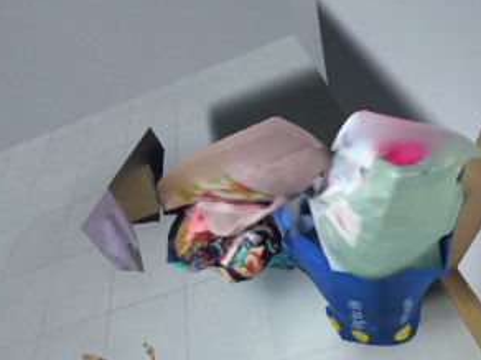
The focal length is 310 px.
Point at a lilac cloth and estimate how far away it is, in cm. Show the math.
Position in the image: (111, 234)
Edge pixels: (99, 248), (131, 227)
Size in the image = √((131 - 99)² + (248 - 227)²) = 38 px
Real size ≈ 16.9 cm
Depth = focal length × real size / size in the image = 310 × 16.9 / 38 = 137.9 cm
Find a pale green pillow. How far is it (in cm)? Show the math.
Position in the image: (386, 173)
Edge pixels: (377, 247), (419, 121)
Size in the image = √((419 - 377)² + (247 - 121)²) = 133 px
Real size ≈ 25.5 cm
Depth = focal length × real size / size in the image = 310 × 25.5 / 133 = 59.4 cm
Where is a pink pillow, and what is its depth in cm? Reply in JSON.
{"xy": [269, 173], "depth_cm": 66.4}
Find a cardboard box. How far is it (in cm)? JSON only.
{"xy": [127, 188], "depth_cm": 155.1}
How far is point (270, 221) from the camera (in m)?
0.987
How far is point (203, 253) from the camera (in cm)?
97.0
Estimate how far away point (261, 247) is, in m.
0.968
